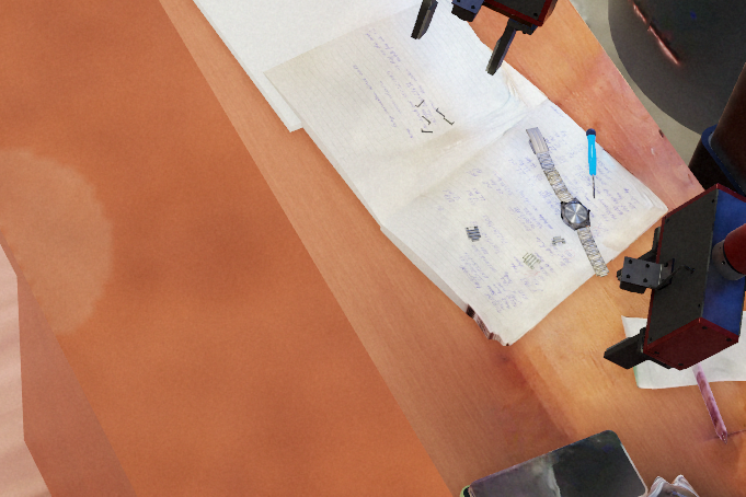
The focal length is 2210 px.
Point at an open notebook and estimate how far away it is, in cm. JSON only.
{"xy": [364, 113], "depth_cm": 233.7}
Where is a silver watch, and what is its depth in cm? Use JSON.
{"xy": [569, 215], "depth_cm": 229.0}
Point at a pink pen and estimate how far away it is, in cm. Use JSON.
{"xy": [720, 430], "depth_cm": 216.9}
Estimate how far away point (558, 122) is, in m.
2.355
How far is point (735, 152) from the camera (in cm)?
255.9
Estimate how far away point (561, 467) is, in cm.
211.7
